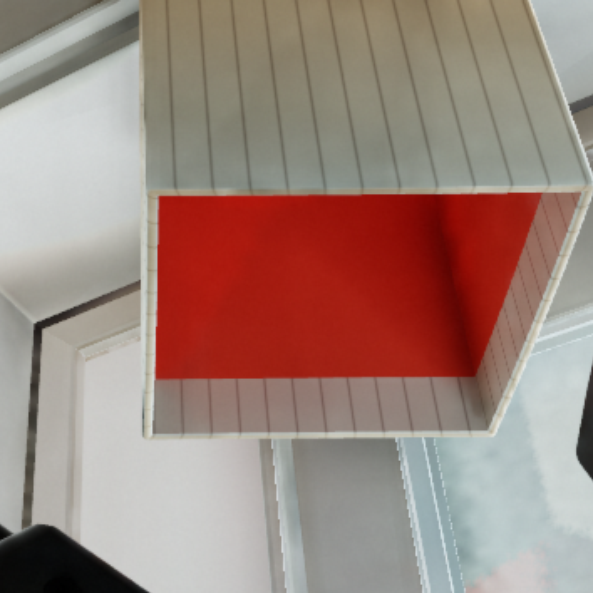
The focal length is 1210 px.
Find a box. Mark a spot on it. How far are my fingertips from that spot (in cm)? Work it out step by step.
Where the fingertips would meet: pixel (268, 326), depth ≈ 17.3 cm
Box: pixel (386, 151), depth ≈ 19.4 cm
Ahead = object depth − fingertip depth = 19.4 − 17.3 = 2.1 cm
Right of the fingertips ≈ 2.1 cm
Down from the fingertips ≈ -2.8 cm
Total distance = √(ahead² + right² + down²) = √(2.1² + 2.1² + (-2.8)²) = 4.1 cm
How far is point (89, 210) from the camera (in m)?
0.316
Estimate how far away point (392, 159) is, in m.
0.193
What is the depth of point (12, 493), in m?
0.310
